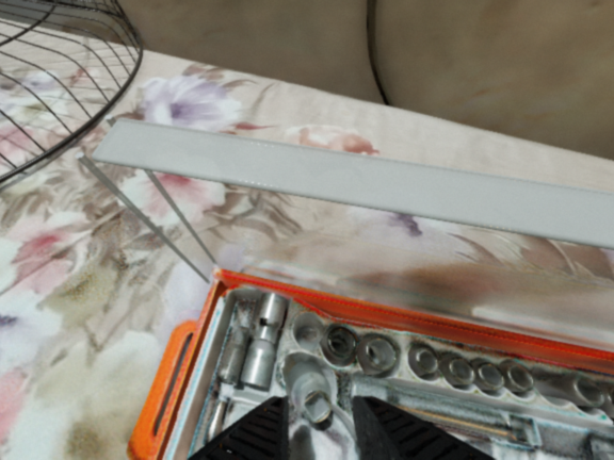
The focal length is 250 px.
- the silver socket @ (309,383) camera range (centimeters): 10.2
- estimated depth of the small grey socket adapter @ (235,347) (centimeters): 11.0
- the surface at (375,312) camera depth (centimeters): 11.8
